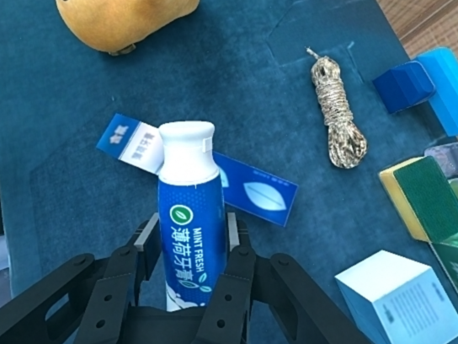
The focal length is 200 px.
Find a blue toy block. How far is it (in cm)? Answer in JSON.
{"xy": [439, 72], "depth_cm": 28.9}
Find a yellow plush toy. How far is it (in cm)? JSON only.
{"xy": [105, 9], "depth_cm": 25.9}
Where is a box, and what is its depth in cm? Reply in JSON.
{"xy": [402, 325], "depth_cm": 21.5}
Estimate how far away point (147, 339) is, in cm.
6.3
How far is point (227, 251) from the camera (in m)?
0.11
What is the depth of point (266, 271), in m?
0.09
